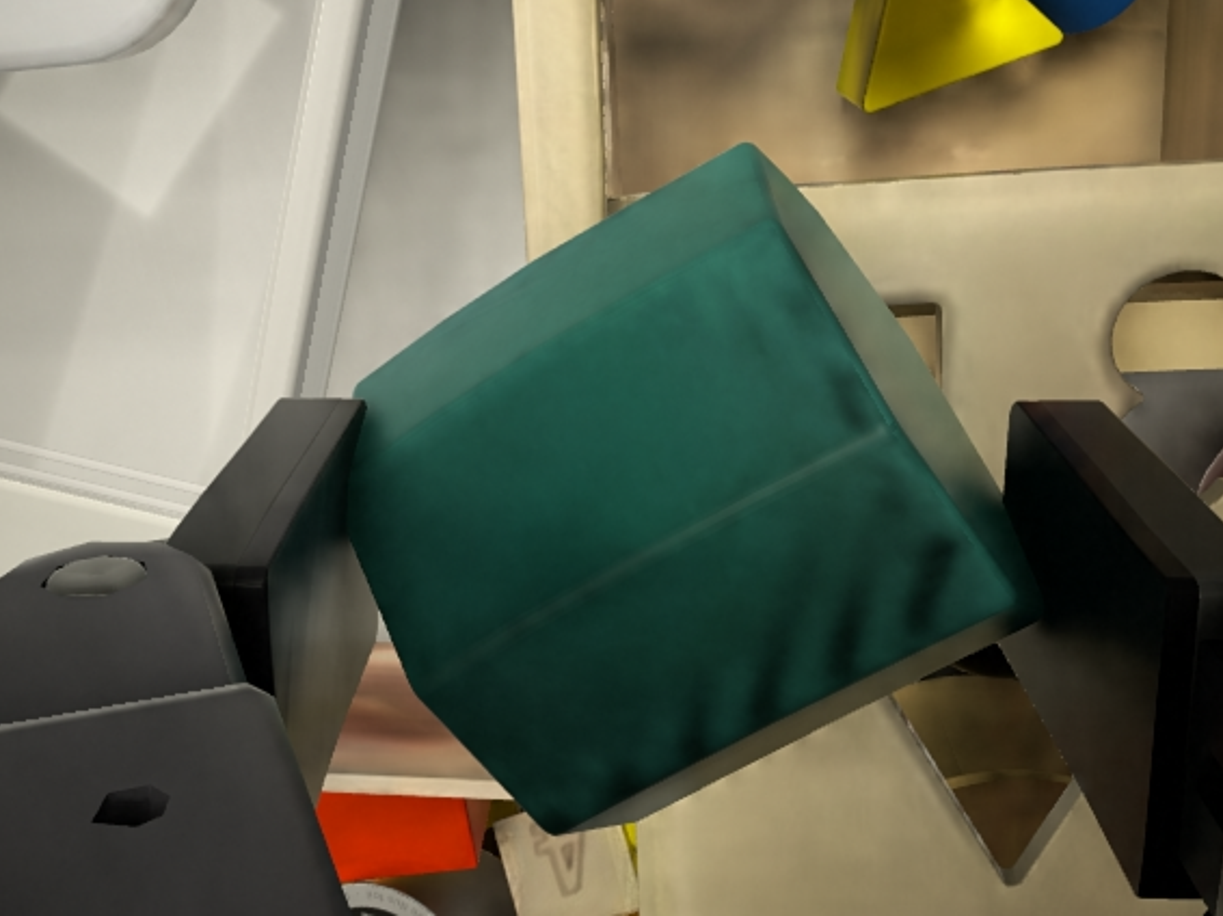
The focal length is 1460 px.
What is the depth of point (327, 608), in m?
0.104
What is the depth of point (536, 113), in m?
0.185
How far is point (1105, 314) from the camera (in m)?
0.205
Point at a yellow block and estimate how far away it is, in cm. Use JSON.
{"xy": [925, 31], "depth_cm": 27.5}
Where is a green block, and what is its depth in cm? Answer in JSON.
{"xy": [677, 534], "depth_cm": 9.9}
